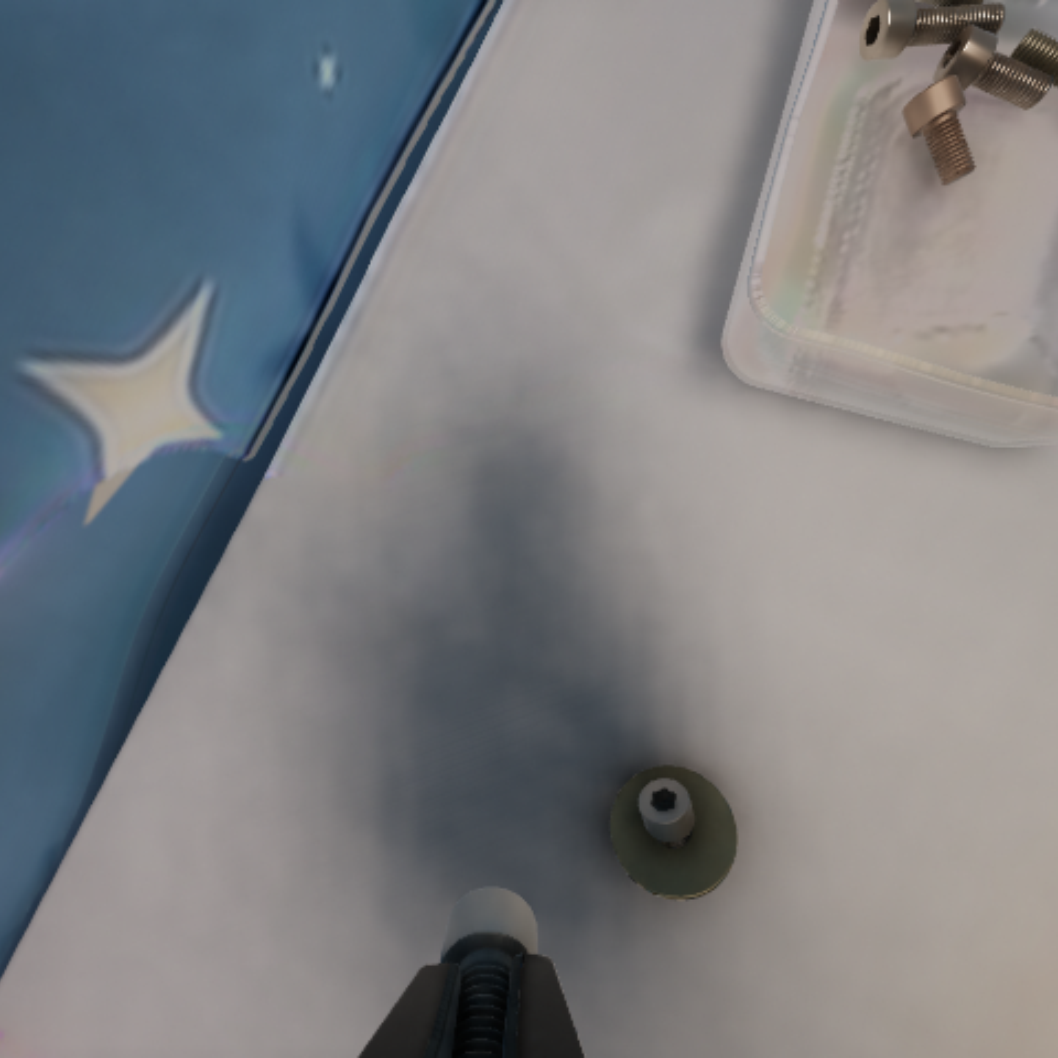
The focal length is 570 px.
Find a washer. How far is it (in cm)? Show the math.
Location: (660, 878)
Edges: (630, 875), (717, 789)
Span in pixels = sqrt((717 - 630)^2 + (875 - 789)^2) = 122 px
Real span: about 3.2 cm
Distance = focal length * real span / span in pixels = 570 * 3.2 / 122 = 15.0 cm
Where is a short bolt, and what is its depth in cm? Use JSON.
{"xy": [1021, 82], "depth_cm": 15.2}
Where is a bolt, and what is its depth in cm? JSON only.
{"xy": [880, 29], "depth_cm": 15.3}
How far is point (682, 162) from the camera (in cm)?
16.8
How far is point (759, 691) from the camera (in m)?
0.162
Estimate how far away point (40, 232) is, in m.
0.097
